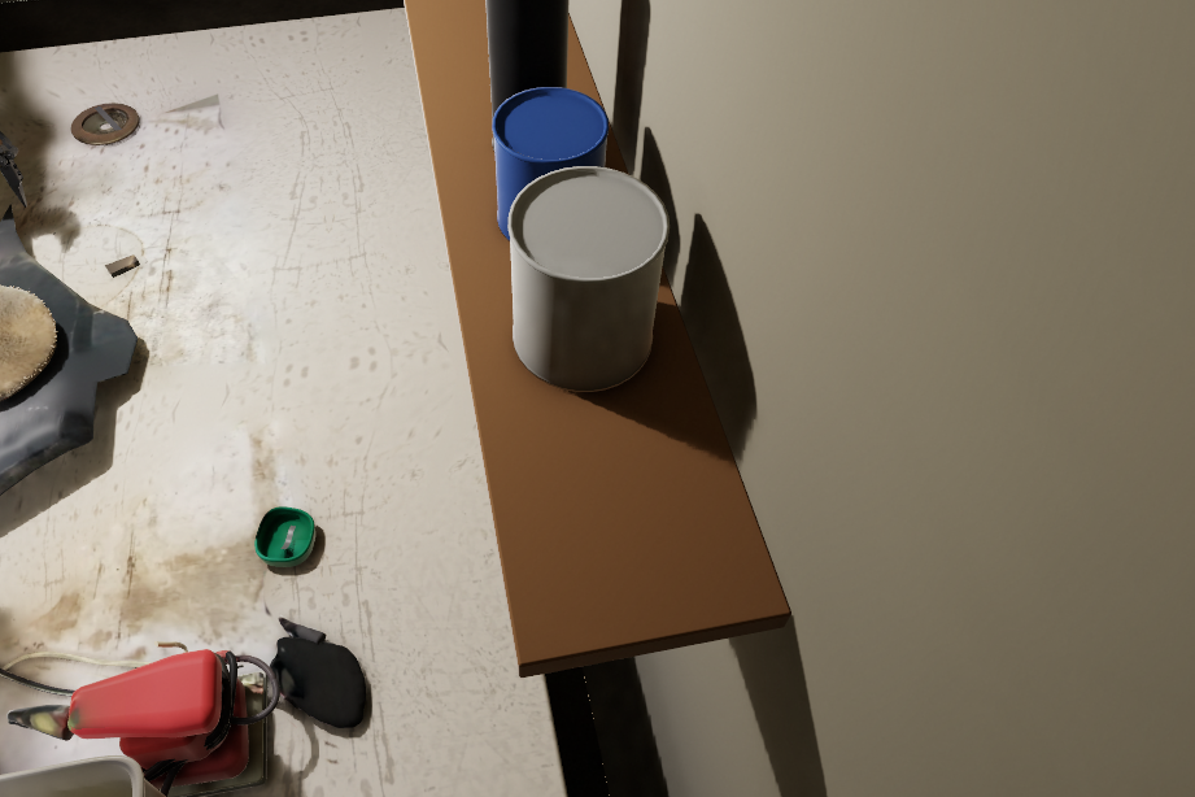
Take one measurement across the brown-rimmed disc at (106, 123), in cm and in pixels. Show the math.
True size ≈ 10.3 cm
Endpoints: (71, 130), (138, 117)
Size in pixels = sqrt((138 - 71)^2 + (130 - 117)^2) = 68 px
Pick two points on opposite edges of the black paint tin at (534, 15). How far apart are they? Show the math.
True size ≈ 6.0 cm
Endpoints: (486, 19), (567, 14)
Size in pixels = sqrt((567 - 486)^2 + (19 - 14)^2) = 81 px
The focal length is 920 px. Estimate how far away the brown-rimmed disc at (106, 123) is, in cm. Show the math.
Distance from the camera = focal length * true size / size in pixels = 920 * 10.3 / 68 = 139.4 cm
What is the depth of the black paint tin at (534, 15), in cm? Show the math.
Distance from the camera = focal length * true size / size in pixels = 920 * 6.0 / 81 = 68.1 cm
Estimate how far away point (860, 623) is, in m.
0.436
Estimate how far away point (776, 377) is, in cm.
49.8
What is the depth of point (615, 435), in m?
0.603
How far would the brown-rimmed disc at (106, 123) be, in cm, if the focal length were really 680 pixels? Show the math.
Distance from the camera = focal length * true size / size in pixels = 680 * 10.3 / 68 = 103.0 cm
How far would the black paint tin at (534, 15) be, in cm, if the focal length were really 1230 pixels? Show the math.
Distance from the camera = focal length * true size / size in pixels = 1230 * 6.0 / 81 = 91.1 cm
